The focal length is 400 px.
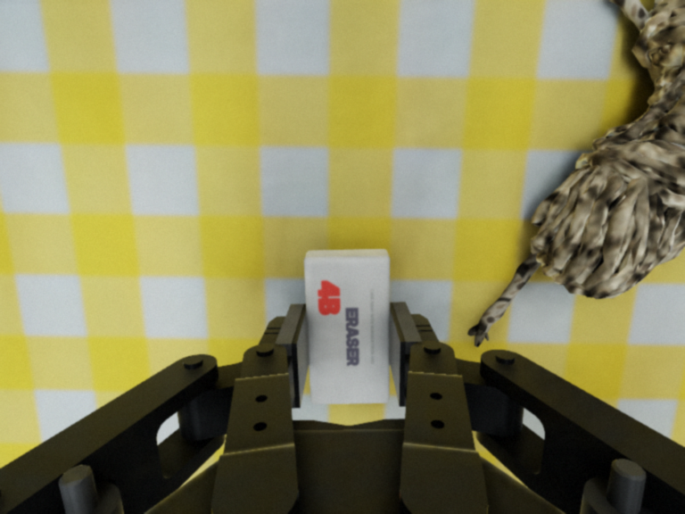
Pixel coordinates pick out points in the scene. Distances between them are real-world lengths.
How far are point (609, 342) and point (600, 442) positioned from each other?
128mm

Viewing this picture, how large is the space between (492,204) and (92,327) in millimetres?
185

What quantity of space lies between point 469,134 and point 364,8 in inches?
2.46

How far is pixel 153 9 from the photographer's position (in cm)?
15.2

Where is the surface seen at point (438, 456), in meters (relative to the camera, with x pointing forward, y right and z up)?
(0.063, 0.015, -0.031)

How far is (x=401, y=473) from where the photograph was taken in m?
0.060

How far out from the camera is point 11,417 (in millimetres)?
192

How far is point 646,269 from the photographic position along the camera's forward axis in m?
0.132

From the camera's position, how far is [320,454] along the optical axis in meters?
0.076

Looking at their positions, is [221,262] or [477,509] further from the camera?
[221,262]

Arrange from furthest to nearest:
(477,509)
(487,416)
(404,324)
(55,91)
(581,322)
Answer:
(581,322) > (55,91) > (404,324) > (487,416) > (477,509)

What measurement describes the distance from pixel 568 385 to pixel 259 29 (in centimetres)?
15.6

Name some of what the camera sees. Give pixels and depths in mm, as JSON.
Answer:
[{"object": "small white block", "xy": [350, 314], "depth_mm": 147}]

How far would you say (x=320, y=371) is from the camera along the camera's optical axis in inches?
6.01

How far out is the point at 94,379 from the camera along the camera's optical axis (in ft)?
0.615

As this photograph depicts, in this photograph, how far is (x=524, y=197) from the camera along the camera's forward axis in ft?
0.553

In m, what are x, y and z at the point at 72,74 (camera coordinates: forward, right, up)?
(0.158, -0.106, 0.072)

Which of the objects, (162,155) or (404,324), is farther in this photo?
(162,155)
